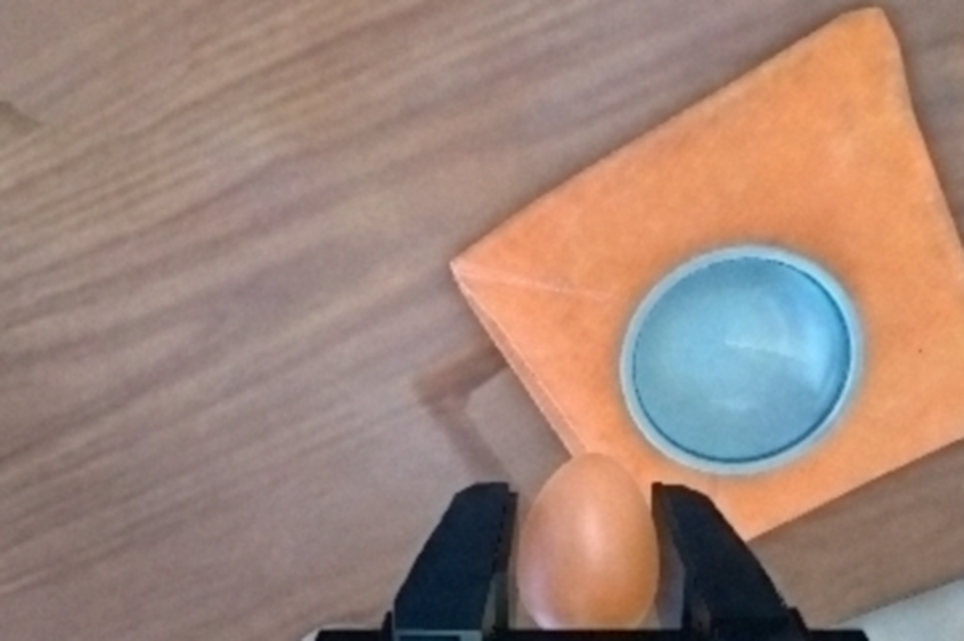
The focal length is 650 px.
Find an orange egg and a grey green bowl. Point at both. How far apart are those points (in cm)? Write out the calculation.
Orange egg: at (586, 520), depth: about 13.1 cm
Grey green bowl: at (758, 321), depth: about 21.1 cm
Difference in the image plane: about 7.1 cm
Depth difference = 21.1 - 13.1 = 8.0 cm
Total distance = sqrt(difference in the image plane^2 + depth difference^2) = sqrt(7.1^2 + 8.0^2) = 10.7 cm
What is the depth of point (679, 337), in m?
0.212
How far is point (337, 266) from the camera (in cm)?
21.5
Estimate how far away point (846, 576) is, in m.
0.248
